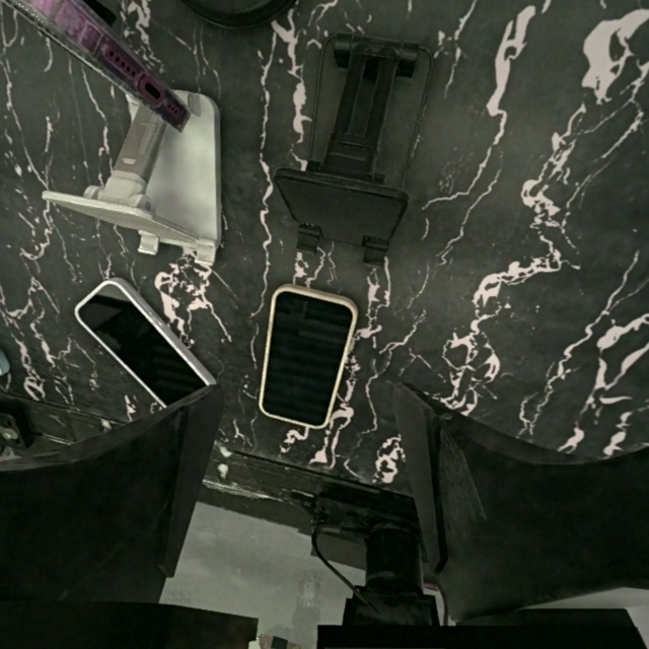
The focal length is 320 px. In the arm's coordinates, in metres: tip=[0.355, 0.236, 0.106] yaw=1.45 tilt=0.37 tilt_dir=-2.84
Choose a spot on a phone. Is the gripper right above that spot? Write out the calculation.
Phone: pixel (329, 318)
Going straight down, the gripper lands at: (345, 276)
Offset right in the picture ≈ -0.012 m
Offset up in the picture ≈ -0.036 m
Picture right, in the arm's axes = (cos(yaw), sin(yaw)) = (cos(1.45), sin(1.45)) = (0.121, 0.993)
Picture up, in the arm's axes = (-sin(yaw), cos(yaw)) = (-0.993, 0.121)
Move = offset right × picture right + offset up × picture up = -0.012 × (0.121, 0.993) + (-0.036) × (-0.993, 0.121) = (0.034, -0.016) m
New position = tip + move = (0.355, 0.236) + (0.034, -0.016) = (0.389, 0.220) m
Length of the move = √(0.034² + (-0.016)²) = 0.038 m
Lined up (within 0.02 m)? 0.038 ≥ 0.02, so no
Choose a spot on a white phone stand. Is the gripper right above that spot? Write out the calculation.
White phone stand: pixel (158, 164)
Going straight down, the gripper lands at: (345, 276)
Offset right in the picture ≈ -0.145 m
Offset up in the picture ≈ 0.086 m
Picture right, in the arm's axes = (cos(yaw), sin(yaw)) = (cos(1.45), sin(1.45)) = (0.121, 0.993)
Picture up, in the arm's axes = (-sin(yaw), cos(yaw)) = (-0.993, 0.121)
Move = offset right × picture right + offset up × picture up = -0.145 × (0.121, 0.993) + 0.086 × (-0.993, 0.121) = (-0.103, -0.134) m
New position = tip + move = (0.355, 0.236) + (-0.103, -0.134) = (0.252, 0.102) m
Length of the move = √((-0.103)² + (-0.134)²) = 0.169 m
Lined up (within 0.02 m)? 0.169 ≥ 0.02, so no
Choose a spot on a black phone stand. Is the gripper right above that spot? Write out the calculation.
Black phone stand: pixel (377, 123)
Going straight down, the gripper lands at: (345, 276)
Offset right in the picture ≈ 0.022 m
Offset up in the picture ≈ 0.104 m
Picture right, in the arm's axes = (cos(yaw), sin(yaw)) = (cos(1.45), sin(1.45)) = (0.121, 0.993)
Picture up, in the arm's axes = (-sin(yaw), cos(yaw)) = (-0.993, 0.121)
Move = offset right × picture right + offset up × picture up = 0.022 × (0.121, 0.993) + 0.104 × (-0.993, 0.121) = (-0.101, 0.034) m
New position = tip + move = (0.355, 0.236) + (-0.101, 0.034) = (0.254, 0.270) m
Length of the move = √((-0.101)² + 0.034²) = 0.107 m
Lined up (within 0.02 m)? 0.107 ≥ 0.02, so no
